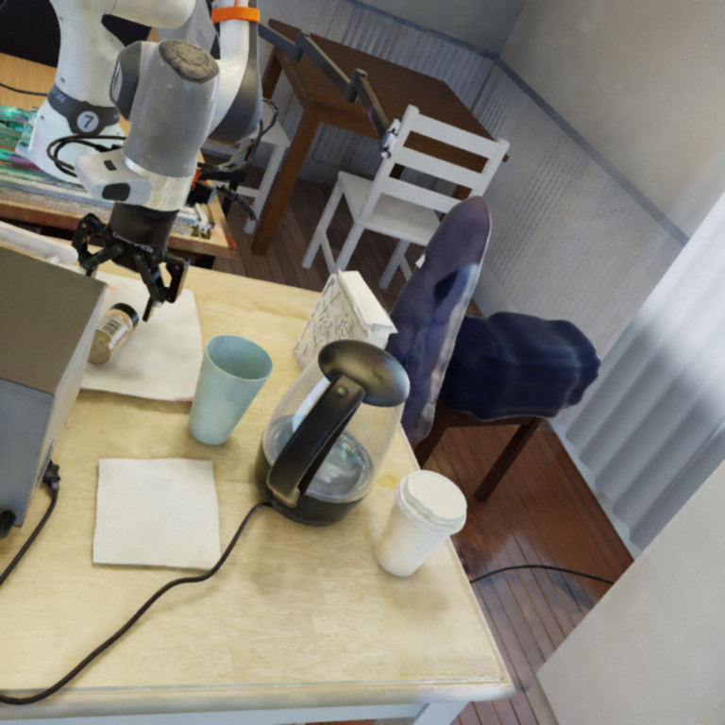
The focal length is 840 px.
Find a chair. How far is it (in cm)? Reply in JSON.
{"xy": [518, 359], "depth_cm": 220.3}
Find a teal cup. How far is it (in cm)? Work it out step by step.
Pixel: (235, 364)
Edges: (189, 431), (250, 340)
Apparent size = √((250 - 189)² + (431 - 340)²) = 110 px
True size ≈ 14.1 cm
Depth = focal length × true size / apparent size = 840 × 14.1 / 110 = 107.7 cm
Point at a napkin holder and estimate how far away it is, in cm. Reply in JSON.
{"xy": [338, 309], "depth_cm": 122.2}
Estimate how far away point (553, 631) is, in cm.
241.0
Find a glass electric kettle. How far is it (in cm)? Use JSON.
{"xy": [302, 460], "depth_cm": 90.7}
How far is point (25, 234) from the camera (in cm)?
91.1
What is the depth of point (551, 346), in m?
2.266
